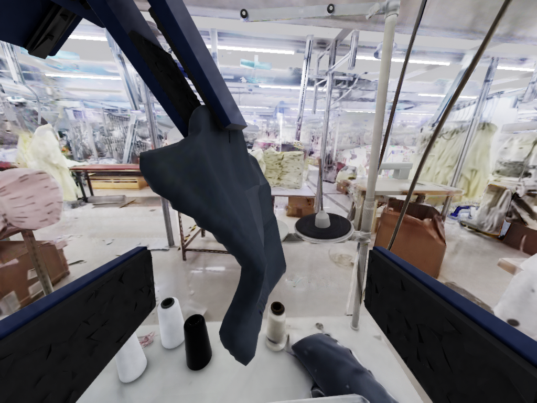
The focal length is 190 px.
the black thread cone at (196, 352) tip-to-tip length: 119mm.
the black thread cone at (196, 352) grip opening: 52mm.
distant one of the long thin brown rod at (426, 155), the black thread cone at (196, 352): The black thread cone.
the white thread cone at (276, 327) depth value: 425mm.
